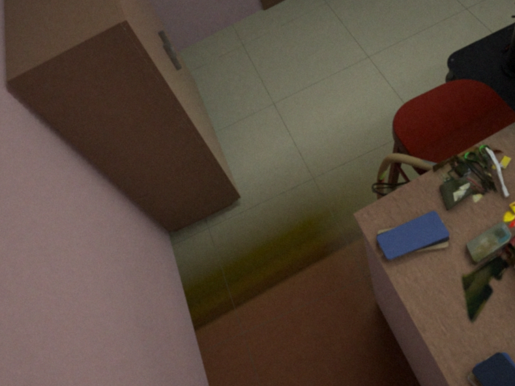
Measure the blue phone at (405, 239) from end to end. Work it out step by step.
Physical size ≈ 16.7 cm
Edges: (382, 250), (442, 223)
Size in the image = sqrt((442 - 382)^2 + (250 - 223)^2) = 66 px
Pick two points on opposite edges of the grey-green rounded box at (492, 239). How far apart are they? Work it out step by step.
Physical size ≈ 11.4 cm
Edges: (468, 256), (509, 229)
Size in the image = sqrt((509 - 468)^2 + (256 - 229)^2) = 49 px
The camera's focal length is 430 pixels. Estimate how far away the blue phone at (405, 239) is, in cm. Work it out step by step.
Distance = focal length * physical size / size in the image = 430 * 16.7 / 66 = 108.8 cm
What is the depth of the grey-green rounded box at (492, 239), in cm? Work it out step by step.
Distance = focal length * physical size / size in the image = 430 * 11.4 / 49 = 100.0 cm
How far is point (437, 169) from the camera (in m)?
1.173
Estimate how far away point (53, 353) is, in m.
1.002
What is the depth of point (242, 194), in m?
2.252
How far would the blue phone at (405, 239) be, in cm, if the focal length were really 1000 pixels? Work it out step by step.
Distance = focal length * physical size / size in the image = 1000 * 16.7 / 66 = 253.0 cm
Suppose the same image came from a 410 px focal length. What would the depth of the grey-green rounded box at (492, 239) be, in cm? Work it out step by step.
Distance = focal length * physical size / size in the image = 410 * 11.4 / 49 = 95.4 cm
